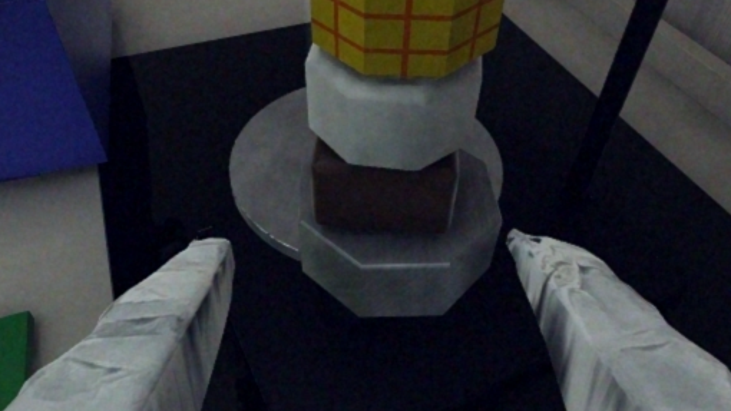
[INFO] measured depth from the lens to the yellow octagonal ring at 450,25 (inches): 3
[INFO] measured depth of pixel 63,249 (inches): 12
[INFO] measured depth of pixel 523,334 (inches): 11
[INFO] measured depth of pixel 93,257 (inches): 12
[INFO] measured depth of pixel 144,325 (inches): 3
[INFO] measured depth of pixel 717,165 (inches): 15
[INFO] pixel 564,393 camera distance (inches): 3
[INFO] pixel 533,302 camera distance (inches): 4
